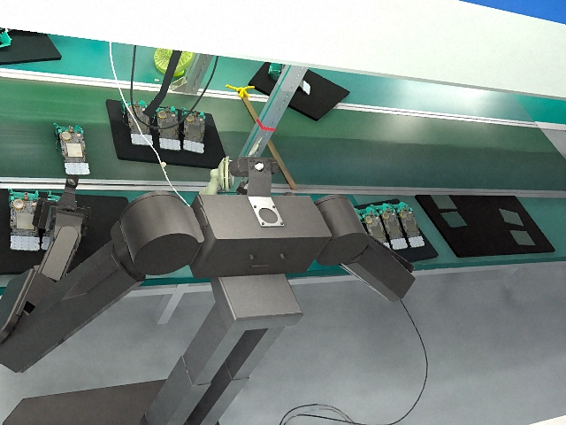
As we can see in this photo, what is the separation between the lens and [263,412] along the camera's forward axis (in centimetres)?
257.5

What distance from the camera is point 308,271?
211.3 cm

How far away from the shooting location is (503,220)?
2.746 m

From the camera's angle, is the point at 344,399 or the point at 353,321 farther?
the point at 353,321

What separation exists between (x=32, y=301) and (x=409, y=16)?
4.949 feet

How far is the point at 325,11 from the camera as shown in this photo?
6.847 feet

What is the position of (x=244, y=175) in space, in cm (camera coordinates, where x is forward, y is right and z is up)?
(142.7, -7.6, 7.2)

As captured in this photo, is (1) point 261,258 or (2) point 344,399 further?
(2) point 344,399

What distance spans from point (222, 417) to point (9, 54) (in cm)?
136.0

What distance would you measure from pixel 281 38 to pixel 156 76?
71.0 centimetres

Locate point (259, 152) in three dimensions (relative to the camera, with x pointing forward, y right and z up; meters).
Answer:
(2.104, -0.068, 0.173)

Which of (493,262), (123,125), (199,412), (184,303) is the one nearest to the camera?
(199,412)

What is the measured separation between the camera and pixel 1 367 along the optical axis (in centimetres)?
227.1

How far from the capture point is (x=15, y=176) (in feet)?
6.167

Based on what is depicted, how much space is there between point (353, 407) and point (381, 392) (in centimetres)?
16.9

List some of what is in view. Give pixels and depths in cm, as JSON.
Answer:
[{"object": "board", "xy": [76, 137], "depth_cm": 201.6}, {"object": "black slab", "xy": [481, 208], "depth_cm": 273.4}]

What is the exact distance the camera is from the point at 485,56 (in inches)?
93.69

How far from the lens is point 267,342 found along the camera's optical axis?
1483mm
